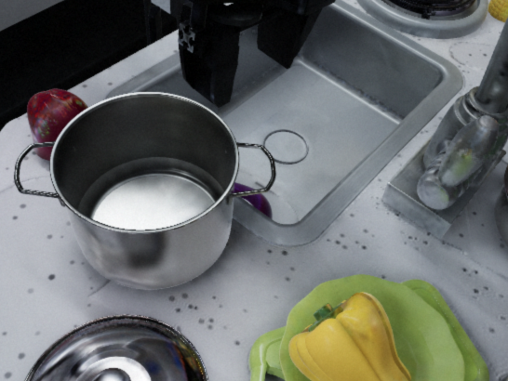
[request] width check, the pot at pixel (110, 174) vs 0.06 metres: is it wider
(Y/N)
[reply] Y
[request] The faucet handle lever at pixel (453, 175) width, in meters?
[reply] 0.020
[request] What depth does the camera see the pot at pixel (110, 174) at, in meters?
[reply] 0.338
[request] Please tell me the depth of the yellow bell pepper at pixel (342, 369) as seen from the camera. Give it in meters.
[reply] 0.238
